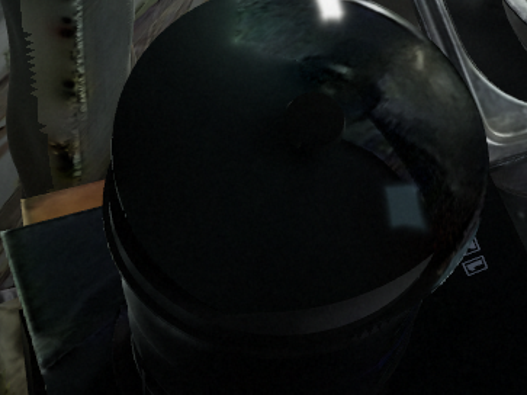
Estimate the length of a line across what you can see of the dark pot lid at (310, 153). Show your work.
True span ≈ 26.7 cm
Opposite edges: (112, 131), (488, 174)
Apparent span = √((488 - 112)² + (174 - 131)²) = 378 px
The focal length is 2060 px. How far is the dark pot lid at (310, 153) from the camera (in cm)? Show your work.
Depth = focal length · true span / apparent span = 2060 · 26.7 / 378 = 145.5 cm
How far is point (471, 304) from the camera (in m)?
1.660
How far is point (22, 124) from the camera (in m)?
1.986
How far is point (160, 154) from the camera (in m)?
1.414
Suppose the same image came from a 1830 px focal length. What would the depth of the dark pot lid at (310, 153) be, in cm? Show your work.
Depth = focal length · true span / apparent span = 1830 · 26.7 / 378 = 129.3 cm
